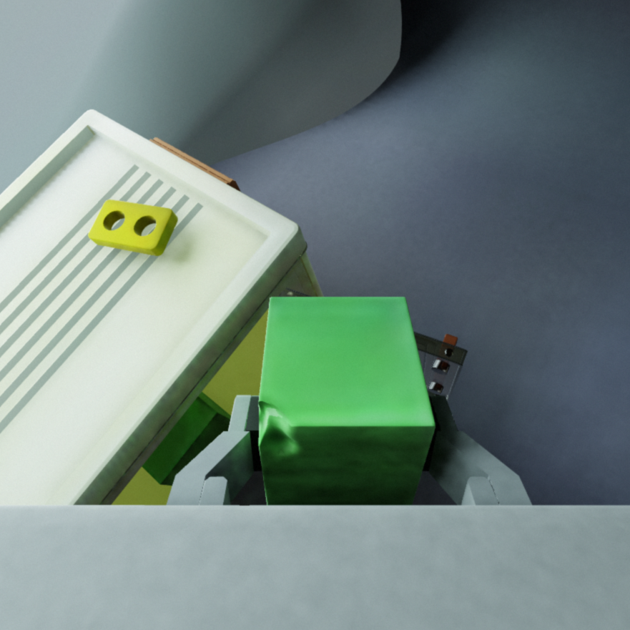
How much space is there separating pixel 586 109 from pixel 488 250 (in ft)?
0.581

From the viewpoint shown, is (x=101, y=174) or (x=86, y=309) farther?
(x=101, y=174)

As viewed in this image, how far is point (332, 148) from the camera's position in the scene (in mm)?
469

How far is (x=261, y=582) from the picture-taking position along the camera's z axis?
0.090 meters

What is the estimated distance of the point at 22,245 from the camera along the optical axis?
27.7 cm

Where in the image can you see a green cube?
(315, 387)

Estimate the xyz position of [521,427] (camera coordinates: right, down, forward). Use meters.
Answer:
(0.150, 0.082, 0.338)

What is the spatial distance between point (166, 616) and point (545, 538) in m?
0.077

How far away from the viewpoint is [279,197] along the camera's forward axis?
0.457m

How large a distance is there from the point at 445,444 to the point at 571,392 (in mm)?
257

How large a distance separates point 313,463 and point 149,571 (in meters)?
0.054

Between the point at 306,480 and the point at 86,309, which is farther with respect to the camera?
the point at 86,309

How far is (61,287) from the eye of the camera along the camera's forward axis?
25.9 centimetres

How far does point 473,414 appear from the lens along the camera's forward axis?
0.347 metres

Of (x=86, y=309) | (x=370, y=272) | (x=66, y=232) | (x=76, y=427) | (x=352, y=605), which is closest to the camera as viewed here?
(x=352, y=605)

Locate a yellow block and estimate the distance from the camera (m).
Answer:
(154, 242), 0.239 m

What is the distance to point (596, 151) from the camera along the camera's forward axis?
0.413 m

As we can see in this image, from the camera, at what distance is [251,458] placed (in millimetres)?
140

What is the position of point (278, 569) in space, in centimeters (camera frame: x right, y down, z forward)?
(-0.7, 5.0, 9.2)
